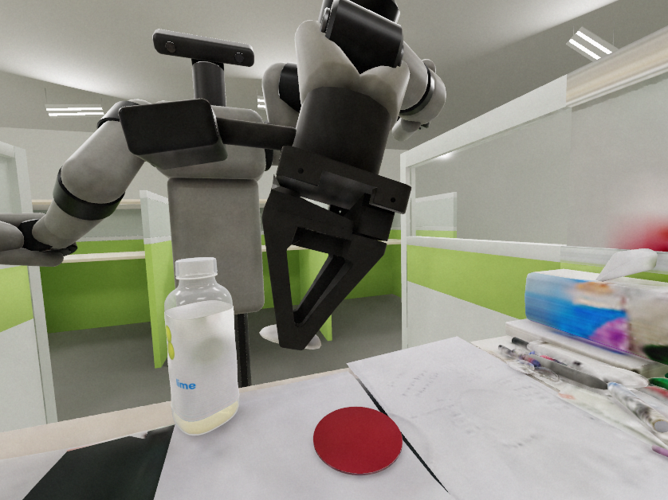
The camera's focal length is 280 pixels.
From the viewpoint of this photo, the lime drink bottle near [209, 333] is 0.282 m away.
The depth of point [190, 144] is 0.139 m.
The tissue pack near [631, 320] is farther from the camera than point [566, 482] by 0.150 m.
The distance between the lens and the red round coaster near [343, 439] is 0.277 m.
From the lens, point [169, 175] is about 0.512 m away.
